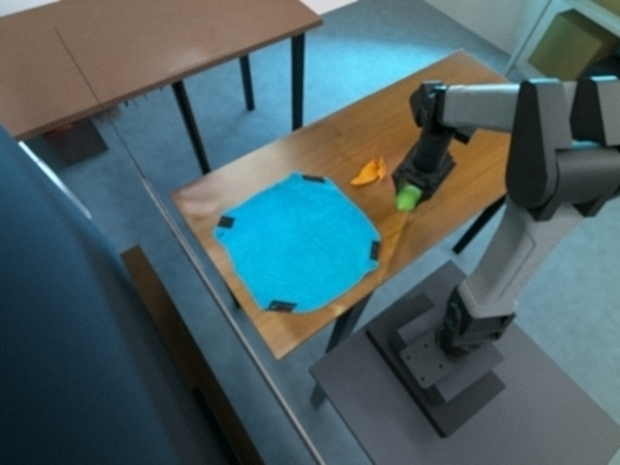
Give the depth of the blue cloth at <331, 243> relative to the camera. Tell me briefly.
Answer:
I'd say 78.8 cm.
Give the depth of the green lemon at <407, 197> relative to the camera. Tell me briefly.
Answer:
I'd say 76.0 cm.
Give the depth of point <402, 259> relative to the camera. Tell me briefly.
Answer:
I'd say 77.7 cm.
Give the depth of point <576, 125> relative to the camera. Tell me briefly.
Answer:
I'd say 36.8 cm.
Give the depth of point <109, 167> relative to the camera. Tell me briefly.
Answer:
I'd say 182.3 cm.
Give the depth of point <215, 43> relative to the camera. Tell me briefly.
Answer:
I'd say 114.6 cm.
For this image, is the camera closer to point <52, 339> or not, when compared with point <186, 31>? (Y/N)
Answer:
Y
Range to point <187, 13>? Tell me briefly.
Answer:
Point <187, 13> sits about 122.7 cm away.
